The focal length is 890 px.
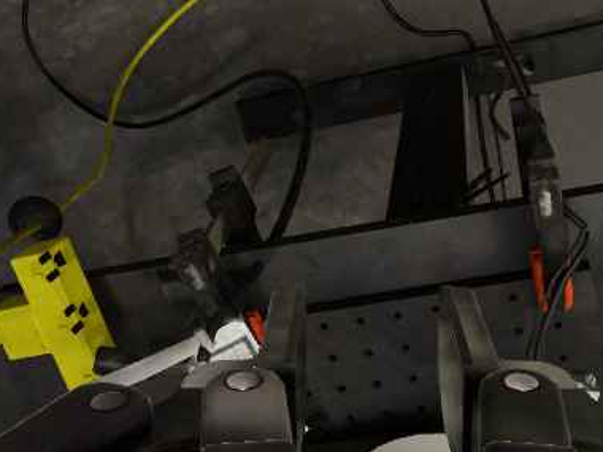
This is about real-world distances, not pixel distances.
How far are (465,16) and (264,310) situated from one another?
2.656 feet

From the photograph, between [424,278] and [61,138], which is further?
[61,138]

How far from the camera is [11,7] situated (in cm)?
139.3

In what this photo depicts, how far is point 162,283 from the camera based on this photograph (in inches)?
24.53

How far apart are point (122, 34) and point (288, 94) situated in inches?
11.56

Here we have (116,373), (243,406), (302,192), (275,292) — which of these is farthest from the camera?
(302,192)

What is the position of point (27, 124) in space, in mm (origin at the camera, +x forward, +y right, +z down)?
(1475, -448, -167)

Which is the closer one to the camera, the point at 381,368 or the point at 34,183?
the point at 381,368

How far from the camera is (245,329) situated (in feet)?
1.913

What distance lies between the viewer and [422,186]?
0.846 m

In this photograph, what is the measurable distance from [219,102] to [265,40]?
0.417ft

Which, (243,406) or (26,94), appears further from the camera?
(26,94)

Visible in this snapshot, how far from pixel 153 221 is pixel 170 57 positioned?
0.945ft

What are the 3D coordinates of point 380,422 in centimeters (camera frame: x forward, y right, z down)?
(62.6, 5.6, 13.9)

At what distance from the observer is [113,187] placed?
150.0cm

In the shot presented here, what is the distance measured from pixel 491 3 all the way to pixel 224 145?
0.473 metres

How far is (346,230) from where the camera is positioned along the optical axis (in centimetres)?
59.2

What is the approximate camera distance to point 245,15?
134.1 cm

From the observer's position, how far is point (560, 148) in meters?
1.351

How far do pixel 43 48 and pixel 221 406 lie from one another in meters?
1.384

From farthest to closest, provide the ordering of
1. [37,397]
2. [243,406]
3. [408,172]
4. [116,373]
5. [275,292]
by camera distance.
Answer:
[408,172] > [37,397] > [116,373] > [275,292] > [243,406]

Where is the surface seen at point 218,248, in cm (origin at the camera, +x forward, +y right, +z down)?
(60.6, -5.6, 1.5)

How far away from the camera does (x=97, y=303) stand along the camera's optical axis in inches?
25.17
